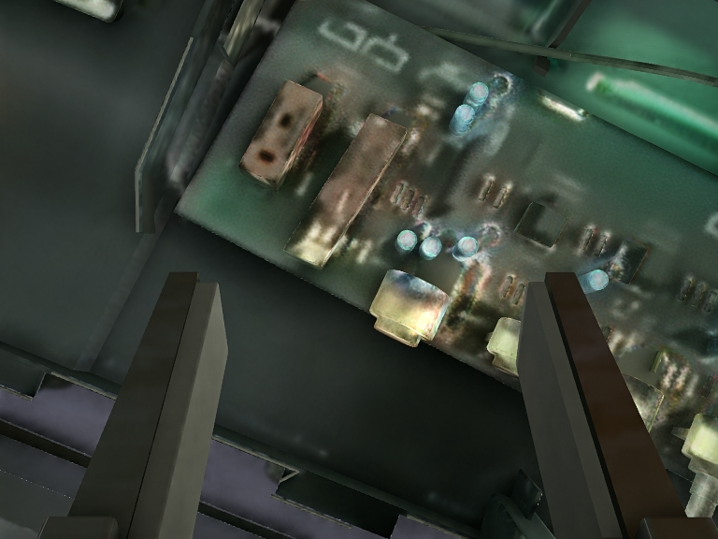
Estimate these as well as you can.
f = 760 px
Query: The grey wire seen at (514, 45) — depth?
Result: 214 millimeters
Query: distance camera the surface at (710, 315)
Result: 209 millimeters
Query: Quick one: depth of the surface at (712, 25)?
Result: 215 millimeters
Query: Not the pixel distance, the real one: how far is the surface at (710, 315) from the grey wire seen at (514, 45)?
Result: 92 millimeters
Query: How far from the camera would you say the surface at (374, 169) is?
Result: 200 millimeters
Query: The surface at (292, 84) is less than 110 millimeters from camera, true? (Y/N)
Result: N
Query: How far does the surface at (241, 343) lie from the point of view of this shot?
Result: 207 millimeters
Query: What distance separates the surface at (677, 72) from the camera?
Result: 210 millimeters
